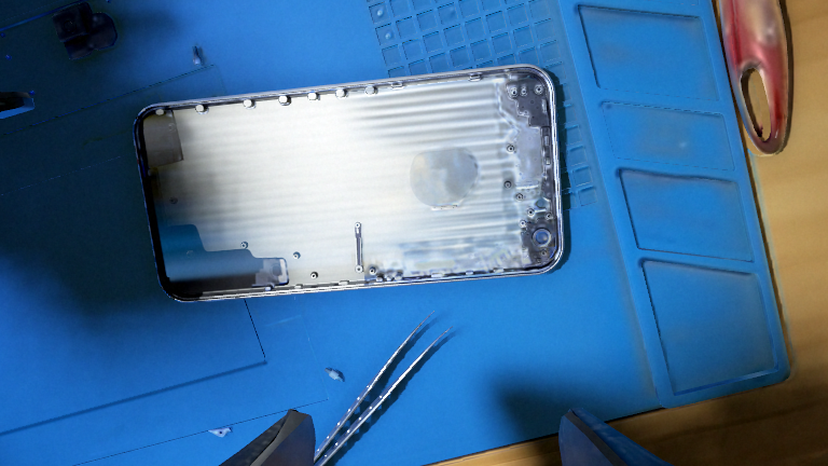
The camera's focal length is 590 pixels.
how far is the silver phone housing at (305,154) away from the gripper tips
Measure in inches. 4.8 inches
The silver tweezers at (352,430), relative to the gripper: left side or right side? left
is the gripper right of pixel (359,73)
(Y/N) Y
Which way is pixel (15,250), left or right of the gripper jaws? left
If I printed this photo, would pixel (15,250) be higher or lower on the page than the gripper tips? higher
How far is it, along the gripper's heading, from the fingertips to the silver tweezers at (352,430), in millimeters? 52 millimeters
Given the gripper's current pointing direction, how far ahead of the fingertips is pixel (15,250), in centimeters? 10.2 centimeters
